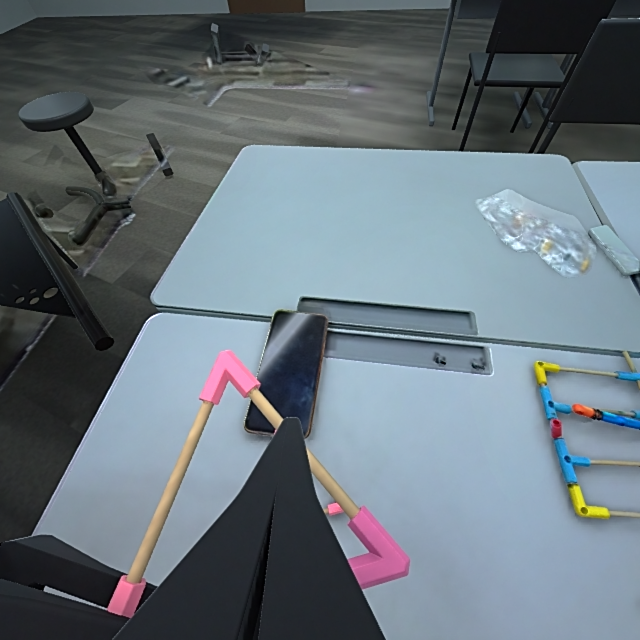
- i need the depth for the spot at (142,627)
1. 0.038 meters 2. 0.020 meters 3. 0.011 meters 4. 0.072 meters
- 1.
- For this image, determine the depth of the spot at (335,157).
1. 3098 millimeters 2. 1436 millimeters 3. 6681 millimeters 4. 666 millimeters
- 4.
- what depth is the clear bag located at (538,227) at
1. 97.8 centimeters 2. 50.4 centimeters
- 2.
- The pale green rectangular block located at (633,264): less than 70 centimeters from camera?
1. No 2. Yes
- 2.
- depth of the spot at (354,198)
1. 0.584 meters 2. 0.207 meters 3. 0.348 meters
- 1.
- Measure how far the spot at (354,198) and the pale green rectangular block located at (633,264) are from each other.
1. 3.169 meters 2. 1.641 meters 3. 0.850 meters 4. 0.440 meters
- 4.
